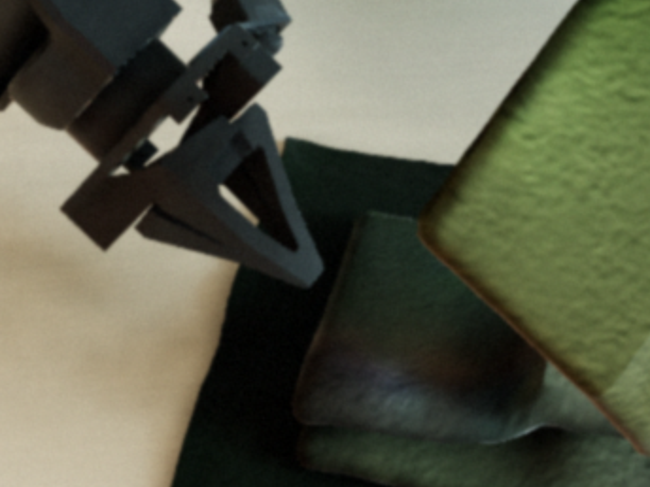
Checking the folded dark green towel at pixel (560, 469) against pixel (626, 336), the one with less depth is pixel (626, 336).
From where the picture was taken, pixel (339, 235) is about 82 cm away.
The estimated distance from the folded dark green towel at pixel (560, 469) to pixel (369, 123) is 28 cm.
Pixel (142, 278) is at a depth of 79 cm.
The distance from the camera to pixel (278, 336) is 76 cm.
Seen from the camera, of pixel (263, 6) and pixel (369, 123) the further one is pixel (369, 123).
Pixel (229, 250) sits 71 cm from the camera.
